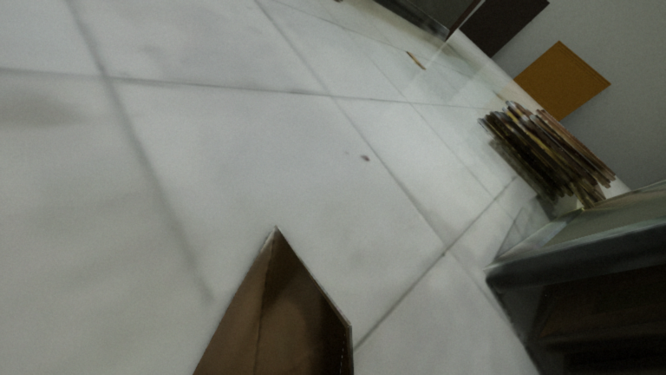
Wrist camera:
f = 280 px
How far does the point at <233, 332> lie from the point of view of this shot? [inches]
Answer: 7.1 inches
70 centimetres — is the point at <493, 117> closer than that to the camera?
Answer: no
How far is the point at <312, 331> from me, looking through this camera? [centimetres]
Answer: 21.2 centimetres
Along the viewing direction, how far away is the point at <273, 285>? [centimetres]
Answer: 21.3 centimetres
